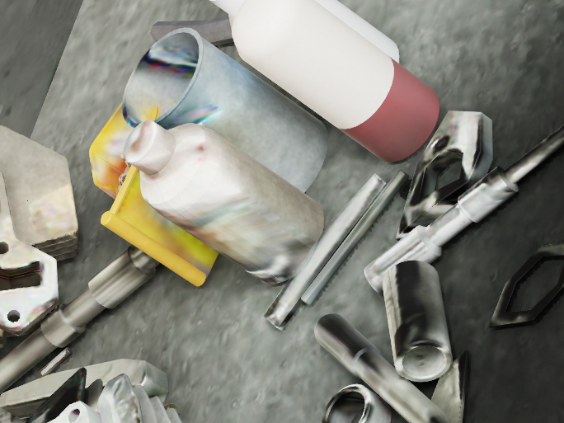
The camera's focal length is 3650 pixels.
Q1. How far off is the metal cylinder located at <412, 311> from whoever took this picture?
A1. Close to 1.87 m.

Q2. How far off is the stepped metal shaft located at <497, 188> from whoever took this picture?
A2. Close to 1.90 m.

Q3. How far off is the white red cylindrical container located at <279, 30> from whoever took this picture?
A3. Close to 1.92 m.

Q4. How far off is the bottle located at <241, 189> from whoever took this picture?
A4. Close to 1.97 m.

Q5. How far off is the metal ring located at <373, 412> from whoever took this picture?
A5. Close to 1.88 m.

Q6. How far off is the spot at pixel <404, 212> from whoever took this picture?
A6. Close to 1.95 m.

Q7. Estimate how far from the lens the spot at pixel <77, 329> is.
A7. 2.14 m or so.

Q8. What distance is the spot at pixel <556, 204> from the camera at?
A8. About 1.88 m.

